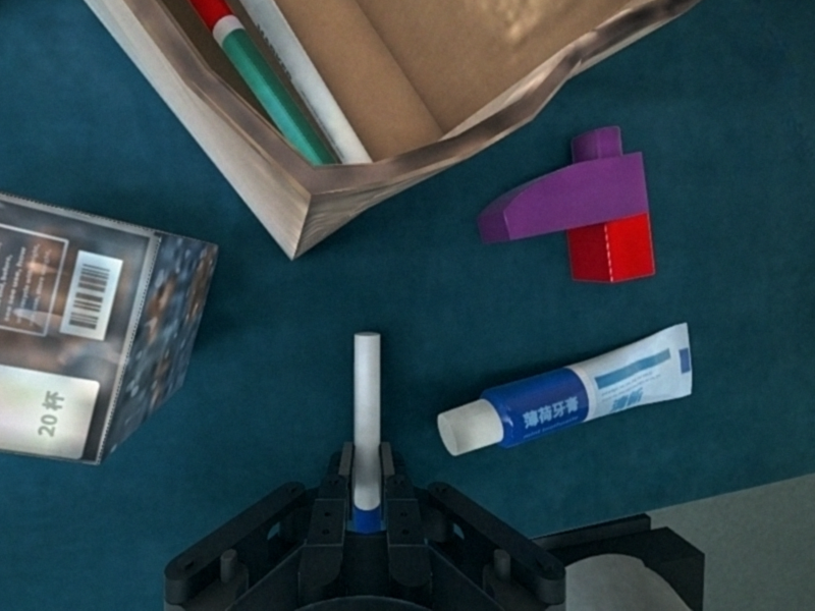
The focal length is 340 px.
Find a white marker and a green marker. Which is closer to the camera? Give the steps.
White marker: at (368, 502), depth ≈ 18.9 cm
Green marker: at (239, 54), depth ≈ 16.8 cm
Compare the depths: 16.8 < 18.9
Answer: green marker
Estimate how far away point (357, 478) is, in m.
0.19
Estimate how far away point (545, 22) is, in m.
0.13
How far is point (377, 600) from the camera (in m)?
0.07
